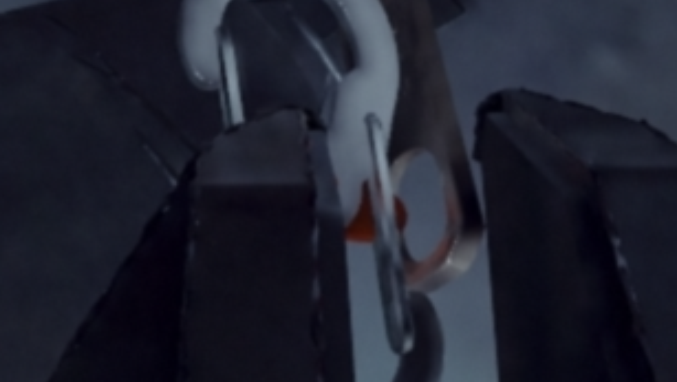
Input: So how far away from us is point (369, 210) in this picture? Measure in cm. Tell me briefly.
Output: Looking through the camera, point (369, 210) is about 10.9 centimeters away.
Input: What's farther from the viewpoint: point (274, 219) or point (431, 69)? Tell me briefly.
Output: Between point (274, 219) and point (431, 69), the more distant from the lens is point (431, 69).
Input: How far does the camera sit from point (157, 149)? Measure in cm. Tell me briefly.
Output: Along the camera's viewing axis, point (157, 149) is 34.9 centimeters out.
Input: Distance from point (578, 343) to point (274, 219)? Measure in cm. Tell me briefly.
Output: From point (274, 219) to point (578, 343) it is 1.5 centimeters.
